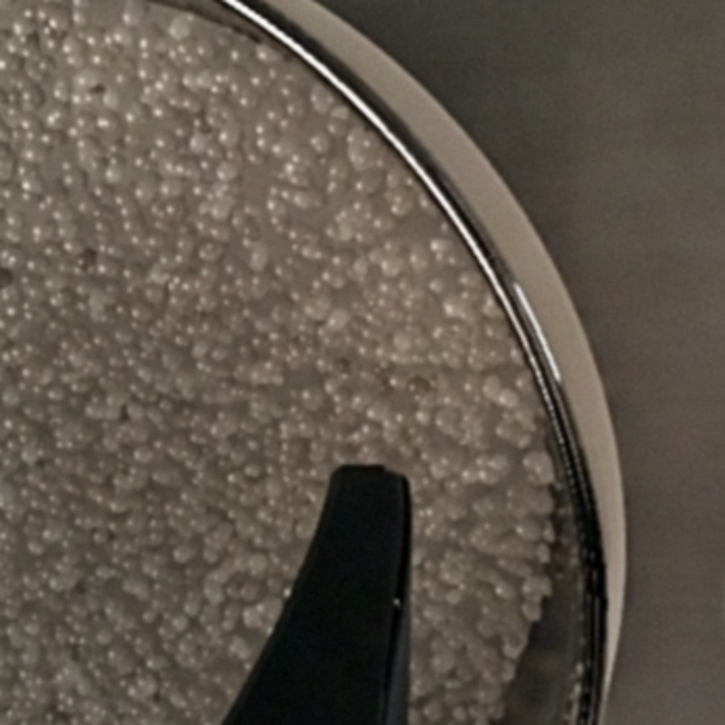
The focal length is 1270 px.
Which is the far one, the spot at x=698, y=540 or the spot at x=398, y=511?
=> The spot at x=698, y=540
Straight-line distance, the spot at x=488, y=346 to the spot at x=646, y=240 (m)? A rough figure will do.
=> 0.04 metres
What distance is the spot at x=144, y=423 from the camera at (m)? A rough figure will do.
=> 0.17 metres
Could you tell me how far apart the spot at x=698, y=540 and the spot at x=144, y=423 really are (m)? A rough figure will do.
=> 0.08 metres
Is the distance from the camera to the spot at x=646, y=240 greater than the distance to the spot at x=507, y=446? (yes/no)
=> Yes
